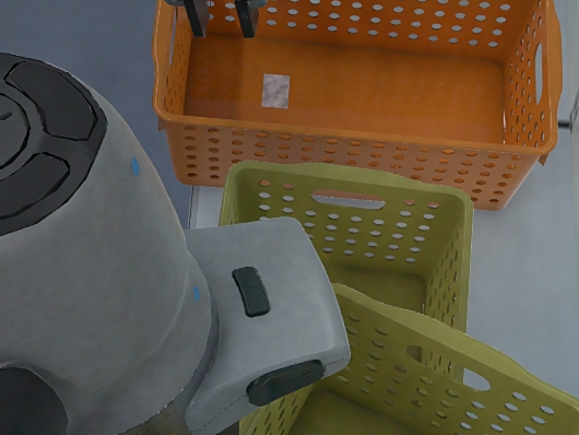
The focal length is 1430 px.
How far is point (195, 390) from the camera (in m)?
0.511
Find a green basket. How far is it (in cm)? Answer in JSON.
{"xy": [435, 281], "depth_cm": 102.2}
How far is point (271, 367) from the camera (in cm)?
52.4
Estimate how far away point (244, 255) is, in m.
0.547
